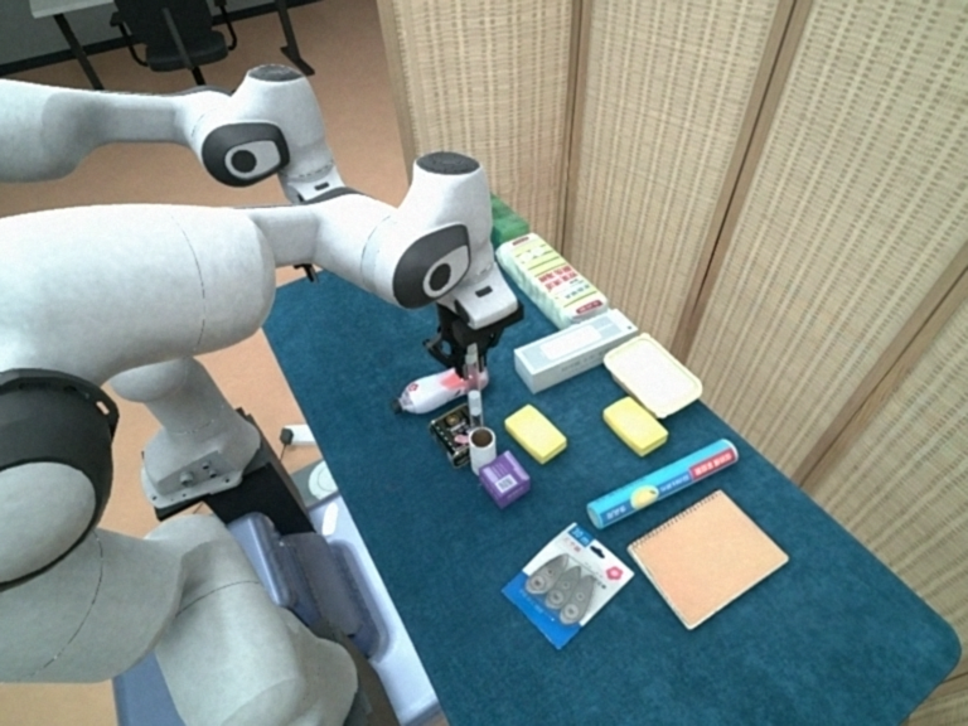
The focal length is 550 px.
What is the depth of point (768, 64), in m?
1.111
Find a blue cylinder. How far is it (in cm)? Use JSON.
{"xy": [691, 474], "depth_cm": 97.9}
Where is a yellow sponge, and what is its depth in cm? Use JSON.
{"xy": [642, 429], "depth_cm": 105.0}
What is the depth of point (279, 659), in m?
0.511
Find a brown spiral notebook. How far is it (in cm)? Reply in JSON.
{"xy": [715, 546], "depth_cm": 92.2}
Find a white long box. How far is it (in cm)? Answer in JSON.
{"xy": [601, 335], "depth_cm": 117.7}
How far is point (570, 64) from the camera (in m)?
1.430
